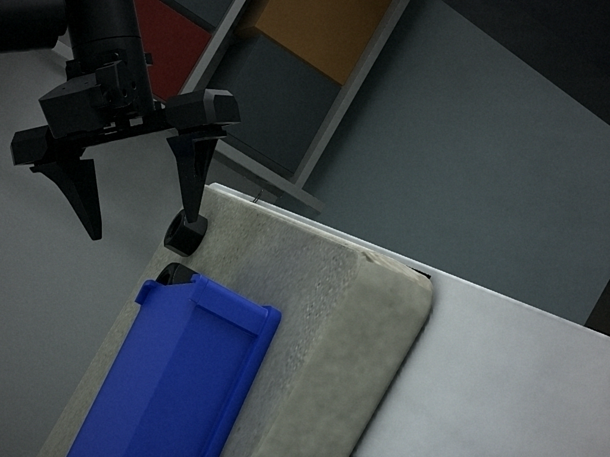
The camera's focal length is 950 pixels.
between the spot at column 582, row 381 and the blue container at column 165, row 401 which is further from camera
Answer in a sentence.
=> When the spot at column 582, row 381 and the blue container at column 165, row 401 are compared by camera distance, the farther is the blue container at column 165, row 401.
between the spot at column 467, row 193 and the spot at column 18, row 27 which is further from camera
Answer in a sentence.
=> When the spot at column 467, row 193 and the spot at column 18, row 27 are compared by camera distance, the farther is the spot at column 467, row 193.
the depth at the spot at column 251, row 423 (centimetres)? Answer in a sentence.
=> The distance between the lens and the spot at column 251, row 423 is 62.3 cm.
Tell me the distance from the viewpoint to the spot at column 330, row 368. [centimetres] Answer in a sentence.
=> Relative to the camera, the spot at column 330, row 368 sits at a depth of 60.3 cm.
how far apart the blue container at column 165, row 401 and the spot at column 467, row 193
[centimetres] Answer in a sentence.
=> The estimated distance from the spot at column 467, row 193 to the blue container at column 165, row 401 is 155.6 cm.
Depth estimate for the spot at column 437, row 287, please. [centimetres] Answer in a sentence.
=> Looking through the camera, the spot at column 437, row 287 is about 63.2 cm away.
